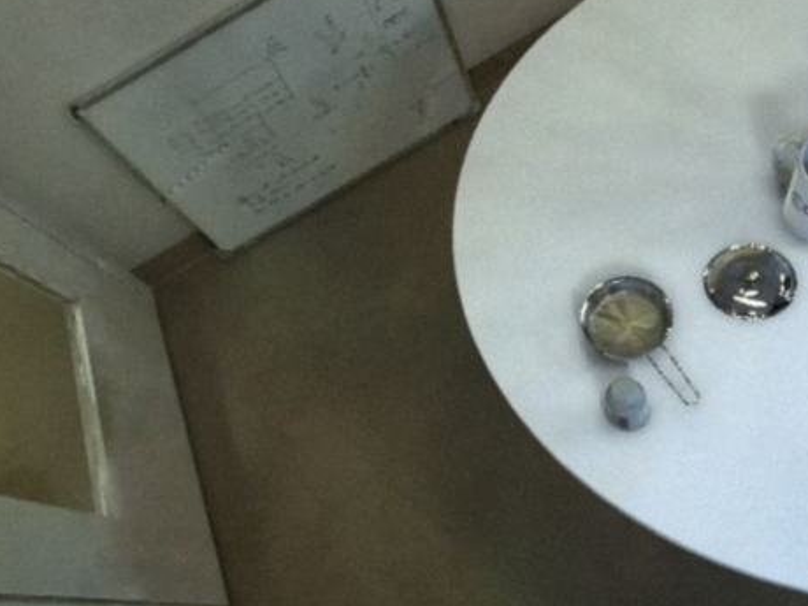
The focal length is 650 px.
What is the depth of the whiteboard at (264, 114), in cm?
167.1
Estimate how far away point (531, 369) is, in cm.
75.2
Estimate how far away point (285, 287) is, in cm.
186.0
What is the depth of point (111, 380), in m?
1.547
